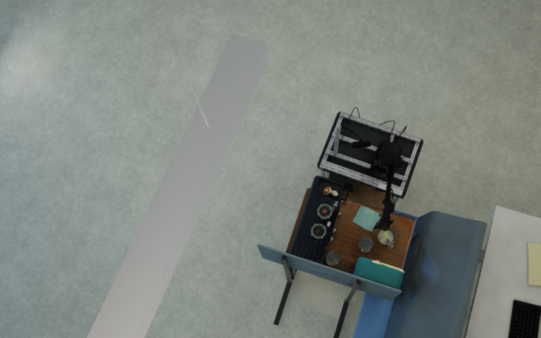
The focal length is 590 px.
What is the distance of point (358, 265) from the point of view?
2847 millimetres

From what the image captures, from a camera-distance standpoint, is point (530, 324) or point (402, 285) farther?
point (402, 285)

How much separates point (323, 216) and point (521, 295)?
1.036 metres

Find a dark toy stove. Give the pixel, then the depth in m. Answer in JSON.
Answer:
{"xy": [318, 210], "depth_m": 3.037}

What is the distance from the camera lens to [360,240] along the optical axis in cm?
303.2

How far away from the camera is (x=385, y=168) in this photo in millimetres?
2991

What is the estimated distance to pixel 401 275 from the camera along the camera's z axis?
281.9 cm

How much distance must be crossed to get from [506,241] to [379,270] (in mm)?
689

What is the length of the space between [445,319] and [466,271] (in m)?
0.248

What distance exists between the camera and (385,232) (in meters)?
2.934

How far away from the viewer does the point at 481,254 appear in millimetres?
3615

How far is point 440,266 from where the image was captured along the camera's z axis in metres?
2.891

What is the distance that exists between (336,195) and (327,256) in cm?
33.1

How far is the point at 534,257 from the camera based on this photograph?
9.554ft

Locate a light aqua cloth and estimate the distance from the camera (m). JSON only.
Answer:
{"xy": [363, 215], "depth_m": 3.063}

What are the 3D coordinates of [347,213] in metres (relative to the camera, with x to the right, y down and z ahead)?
(0.407, 0.232, 3.081)

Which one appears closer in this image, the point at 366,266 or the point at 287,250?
the point at 366,266

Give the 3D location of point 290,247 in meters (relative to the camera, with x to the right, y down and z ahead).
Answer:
(0.106, 0.407, 3.042)
